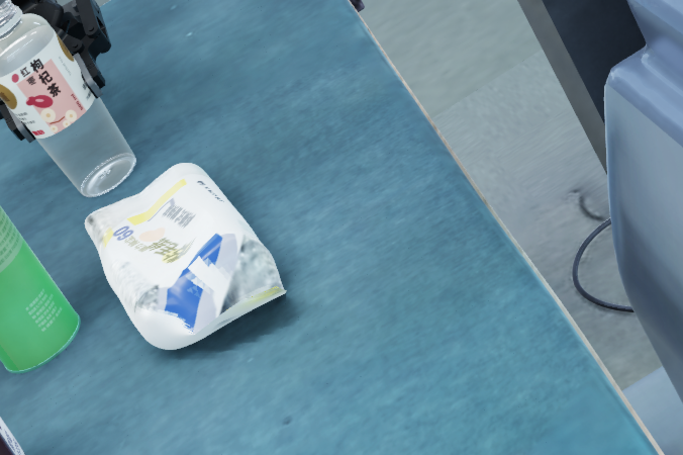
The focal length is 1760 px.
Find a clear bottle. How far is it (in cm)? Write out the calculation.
Pixel: (69, 121)
Edges: (21, 120), (81, 78)
Size in the image = sqrt((81 - 21)^2 + (120 - 78)^2) = 73 px
Actual size ≈ 5.9 cm
Depth = focal length * actual size / size in the image = 1760 * 5.9 / 73 = 142.2 cm
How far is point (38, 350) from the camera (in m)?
1.266
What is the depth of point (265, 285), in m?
1.165
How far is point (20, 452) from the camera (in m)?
1.154
